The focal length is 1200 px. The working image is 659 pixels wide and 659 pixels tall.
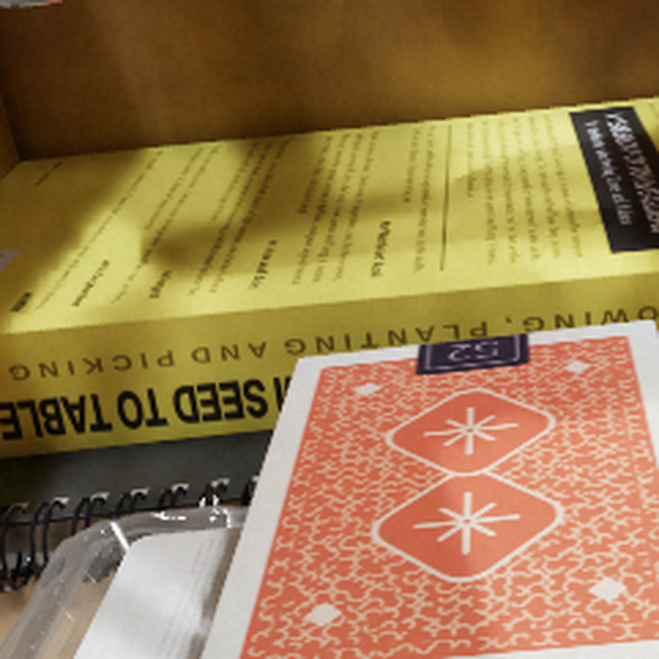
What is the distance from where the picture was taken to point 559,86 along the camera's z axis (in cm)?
36.7

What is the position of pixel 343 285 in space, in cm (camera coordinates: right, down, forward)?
(0.3, -0.9, 26.1)

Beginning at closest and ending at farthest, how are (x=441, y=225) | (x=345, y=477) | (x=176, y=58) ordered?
(x=345, y=477) < (x=441, y=225) < (x=176, y=58)

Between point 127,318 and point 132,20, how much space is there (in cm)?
14.4

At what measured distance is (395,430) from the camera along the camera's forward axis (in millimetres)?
190

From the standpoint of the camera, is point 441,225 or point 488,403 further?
point 441,225

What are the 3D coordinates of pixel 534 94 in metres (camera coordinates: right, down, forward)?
(0.064, -0.073, 0.369)

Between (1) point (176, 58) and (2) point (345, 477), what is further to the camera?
(1) point (176, 58)

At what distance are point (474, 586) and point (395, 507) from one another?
23mm

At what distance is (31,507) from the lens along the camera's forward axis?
25.5 cm

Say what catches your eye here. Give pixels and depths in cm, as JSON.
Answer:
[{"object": "yellow book", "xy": [149, 293], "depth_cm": 27.4}]

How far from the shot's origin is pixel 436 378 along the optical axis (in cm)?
20.4

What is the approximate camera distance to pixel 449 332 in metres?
0.253

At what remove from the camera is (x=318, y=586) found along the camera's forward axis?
0.156 m

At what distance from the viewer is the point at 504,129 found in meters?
0.355

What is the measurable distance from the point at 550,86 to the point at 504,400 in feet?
0.654

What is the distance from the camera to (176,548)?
0.705 ft

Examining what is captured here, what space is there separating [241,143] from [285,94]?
0.020 metres
